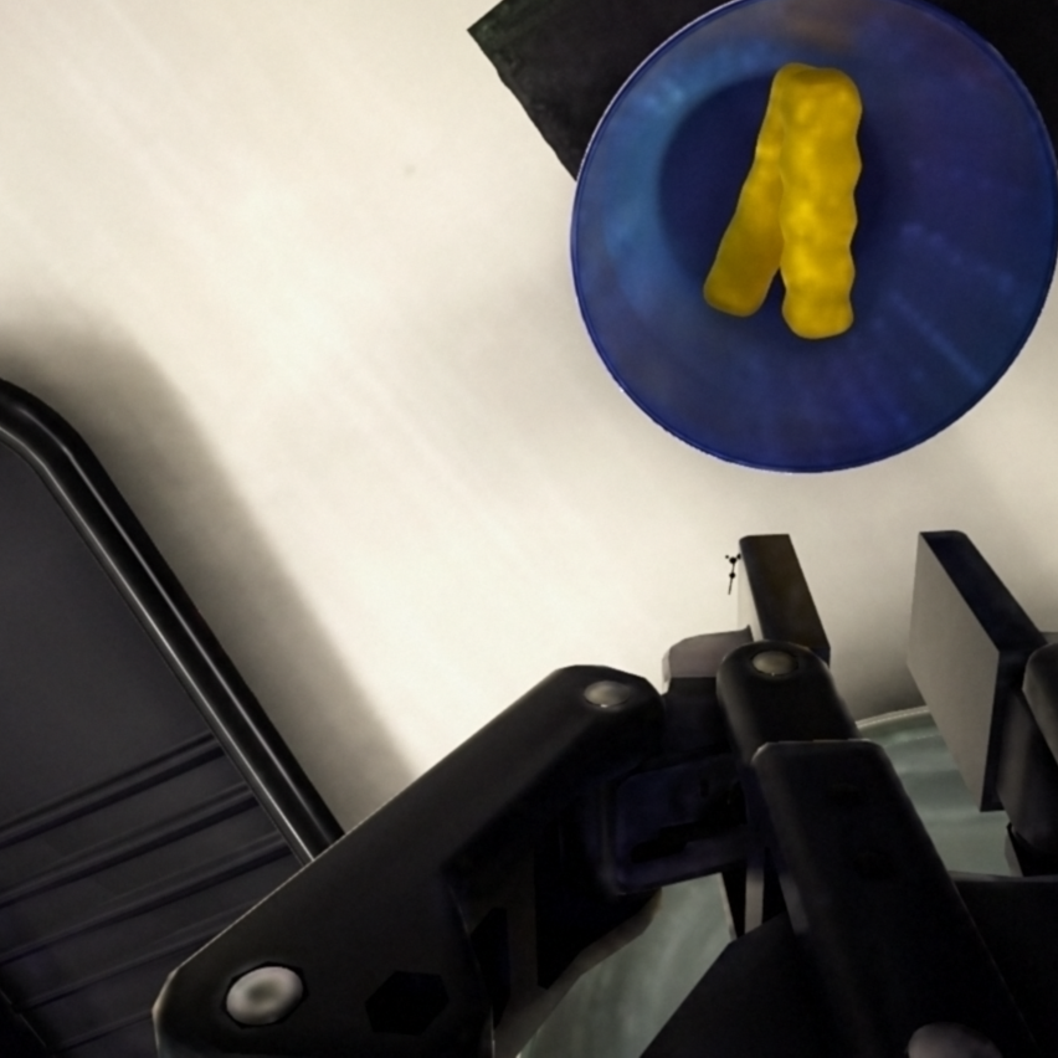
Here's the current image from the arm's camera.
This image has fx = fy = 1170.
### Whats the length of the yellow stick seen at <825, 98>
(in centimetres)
5.2 cm

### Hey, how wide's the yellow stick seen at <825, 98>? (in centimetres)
1.4 cm

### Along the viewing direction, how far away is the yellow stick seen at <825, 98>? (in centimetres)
20.7 cm

